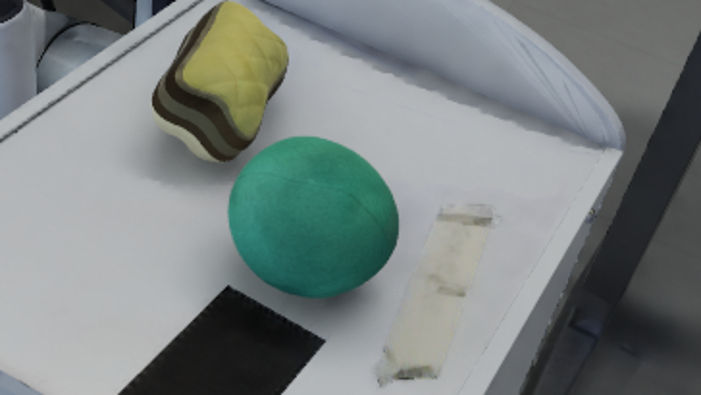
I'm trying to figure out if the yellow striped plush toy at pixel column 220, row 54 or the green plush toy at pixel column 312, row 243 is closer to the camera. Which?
the green plush toy
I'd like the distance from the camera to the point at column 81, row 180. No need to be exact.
49 centimetres
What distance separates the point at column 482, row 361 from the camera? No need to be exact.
45 centimetres
